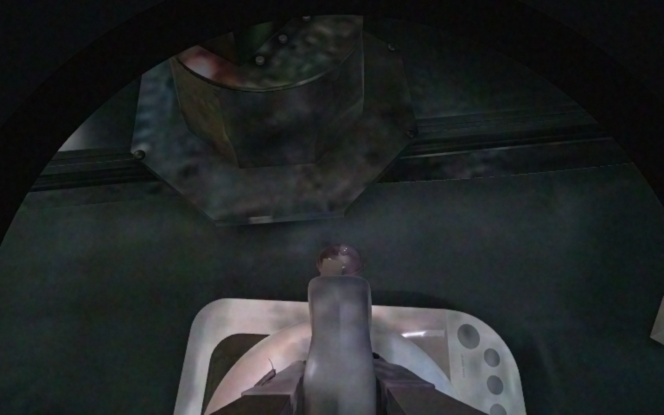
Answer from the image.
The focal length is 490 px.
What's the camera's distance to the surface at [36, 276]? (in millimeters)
It's roughly 318 mm from the lens.
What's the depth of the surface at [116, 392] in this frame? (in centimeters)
Depth: 28.2 cm.
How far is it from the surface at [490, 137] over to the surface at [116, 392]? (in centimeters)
Approximately 30.1 cm.
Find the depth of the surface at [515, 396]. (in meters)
Roughly 0.262 m from the viewpoint.
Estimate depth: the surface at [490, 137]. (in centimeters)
It's roughly 36.3 cm from the lens.
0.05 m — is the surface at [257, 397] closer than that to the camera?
no
